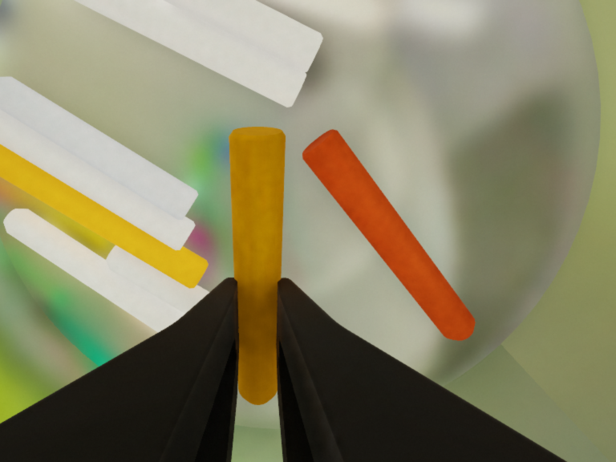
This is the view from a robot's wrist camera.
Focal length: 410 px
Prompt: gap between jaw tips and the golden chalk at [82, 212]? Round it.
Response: 5 cm in a straight line.

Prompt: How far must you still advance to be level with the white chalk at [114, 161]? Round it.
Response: About 2 cm.

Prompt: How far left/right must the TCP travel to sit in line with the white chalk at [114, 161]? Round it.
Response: 4 cm left to line up with the white chalk at [114, 161].

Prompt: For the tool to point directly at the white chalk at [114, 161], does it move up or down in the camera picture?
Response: Needs to go up.

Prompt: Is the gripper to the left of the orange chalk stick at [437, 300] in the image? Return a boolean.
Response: True

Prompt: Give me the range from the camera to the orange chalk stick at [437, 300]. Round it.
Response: Its depth is about 11 cm.

